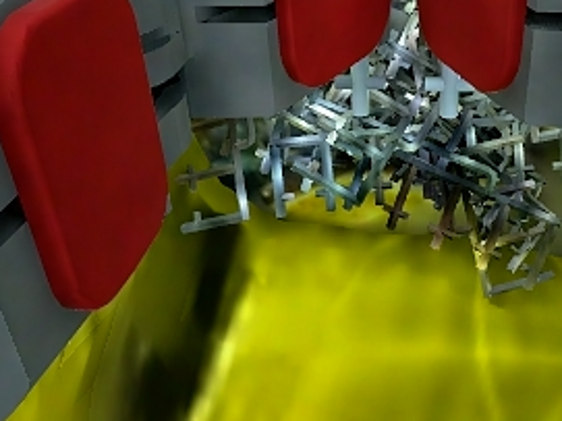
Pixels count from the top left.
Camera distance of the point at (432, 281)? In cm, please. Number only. 31.1
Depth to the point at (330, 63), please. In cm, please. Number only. 11.0
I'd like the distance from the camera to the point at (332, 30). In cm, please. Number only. 10.8
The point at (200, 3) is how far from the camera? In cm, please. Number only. 9.8
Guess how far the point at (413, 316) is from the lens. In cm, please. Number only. 29.2
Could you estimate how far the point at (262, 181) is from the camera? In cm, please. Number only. 35.8
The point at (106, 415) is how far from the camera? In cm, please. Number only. 25.8
